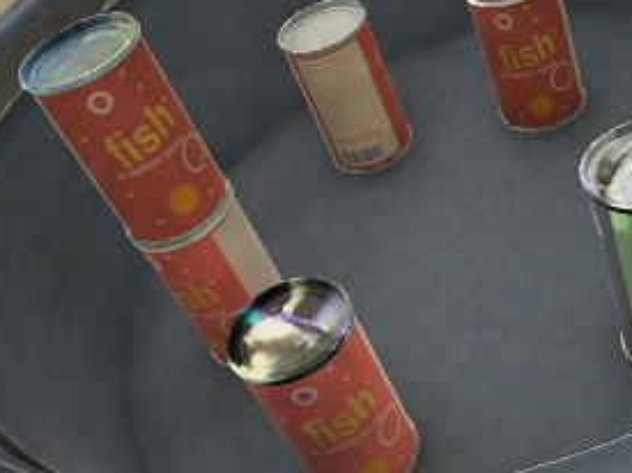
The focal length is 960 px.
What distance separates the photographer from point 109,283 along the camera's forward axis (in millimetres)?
538

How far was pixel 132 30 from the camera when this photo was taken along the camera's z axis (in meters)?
0.398

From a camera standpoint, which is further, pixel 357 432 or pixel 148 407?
pixel 148 407

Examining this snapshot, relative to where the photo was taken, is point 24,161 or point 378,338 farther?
point 24,161

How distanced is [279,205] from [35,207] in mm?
136

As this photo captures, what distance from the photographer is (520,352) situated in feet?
1.404

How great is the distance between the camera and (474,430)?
1.338 feet

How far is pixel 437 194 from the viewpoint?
528 mm

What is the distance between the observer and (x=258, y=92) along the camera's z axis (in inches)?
24.67

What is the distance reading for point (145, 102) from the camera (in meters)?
0.394

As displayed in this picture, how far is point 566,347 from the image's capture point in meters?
0.420

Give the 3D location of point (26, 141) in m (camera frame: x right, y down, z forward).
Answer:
(-0.148, -0.049, 0.517)

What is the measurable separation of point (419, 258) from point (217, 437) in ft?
0.440

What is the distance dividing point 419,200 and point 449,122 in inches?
2.66

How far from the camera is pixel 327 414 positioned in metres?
0.364

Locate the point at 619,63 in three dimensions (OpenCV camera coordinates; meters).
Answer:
(0.179, -0.103, 0.552)

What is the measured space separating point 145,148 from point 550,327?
0.194 m

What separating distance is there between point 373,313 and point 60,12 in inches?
9.50

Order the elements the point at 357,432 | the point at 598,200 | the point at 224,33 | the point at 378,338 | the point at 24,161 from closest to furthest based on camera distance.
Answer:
the point at 598,200 < the point at 357,432 < the point at 378,338 < the point at 24,161 < the point at 224,33

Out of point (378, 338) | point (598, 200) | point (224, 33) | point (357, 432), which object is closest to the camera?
point (598, 200)

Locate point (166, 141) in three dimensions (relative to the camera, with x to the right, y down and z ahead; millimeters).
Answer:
(-61, -39, 405)

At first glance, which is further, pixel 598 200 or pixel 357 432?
pixel 357 432

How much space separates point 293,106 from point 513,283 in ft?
0.780
